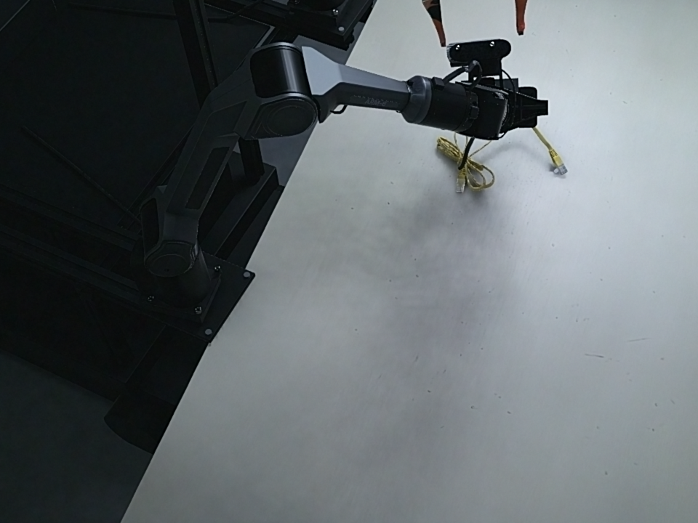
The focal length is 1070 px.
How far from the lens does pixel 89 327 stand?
2105 millimetres

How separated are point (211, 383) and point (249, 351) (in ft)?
0.217

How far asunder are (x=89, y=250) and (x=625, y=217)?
912mm

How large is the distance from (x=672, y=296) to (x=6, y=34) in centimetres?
115.2

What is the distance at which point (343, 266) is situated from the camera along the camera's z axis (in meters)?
1.537

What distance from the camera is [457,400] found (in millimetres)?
1407

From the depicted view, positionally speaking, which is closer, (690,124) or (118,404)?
(690,124)

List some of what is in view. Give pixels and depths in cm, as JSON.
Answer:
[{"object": "yellow ethernet cable", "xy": [480, 167], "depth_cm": 160.8}]

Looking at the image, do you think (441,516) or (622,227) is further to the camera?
(622,227)

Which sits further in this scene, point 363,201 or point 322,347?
point 363,201

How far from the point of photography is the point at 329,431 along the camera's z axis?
1.394 meters

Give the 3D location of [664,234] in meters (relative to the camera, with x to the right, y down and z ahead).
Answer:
(0.453, -0.039, 1.535)

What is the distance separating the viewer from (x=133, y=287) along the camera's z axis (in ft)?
5.050

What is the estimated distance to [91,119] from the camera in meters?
1.757

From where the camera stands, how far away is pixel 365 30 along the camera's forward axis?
180.3 centimetres

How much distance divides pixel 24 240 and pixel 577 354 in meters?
0.818

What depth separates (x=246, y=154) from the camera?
2.225 meters

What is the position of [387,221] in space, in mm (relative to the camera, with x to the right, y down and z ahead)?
(57, -58, 1577)
